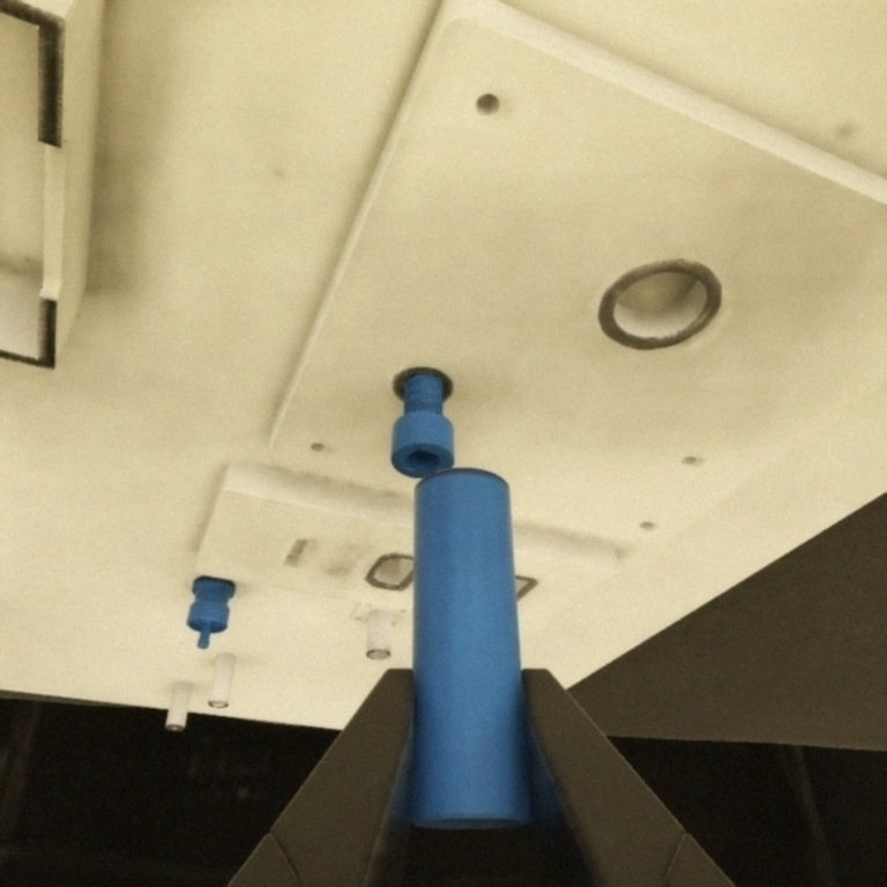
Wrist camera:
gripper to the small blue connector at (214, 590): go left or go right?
Left
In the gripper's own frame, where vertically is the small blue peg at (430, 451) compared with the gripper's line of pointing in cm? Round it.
1 cm up
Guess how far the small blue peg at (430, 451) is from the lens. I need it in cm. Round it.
15 cm
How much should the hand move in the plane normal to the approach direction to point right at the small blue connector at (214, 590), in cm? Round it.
8 cm left, 8 cm down
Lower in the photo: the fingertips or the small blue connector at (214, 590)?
The fingertips
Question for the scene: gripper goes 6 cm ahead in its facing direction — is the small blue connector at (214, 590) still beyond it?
Yep
